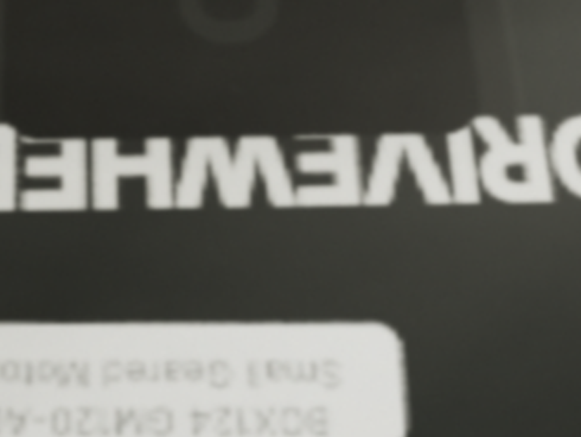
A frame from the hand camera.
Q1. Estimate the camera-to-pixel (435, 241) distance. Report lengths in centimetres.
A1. 12.2

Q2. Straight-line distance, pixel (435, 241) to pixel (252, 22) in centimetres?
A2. 2.0

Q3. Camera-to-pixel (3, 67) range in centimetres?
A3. 12.7

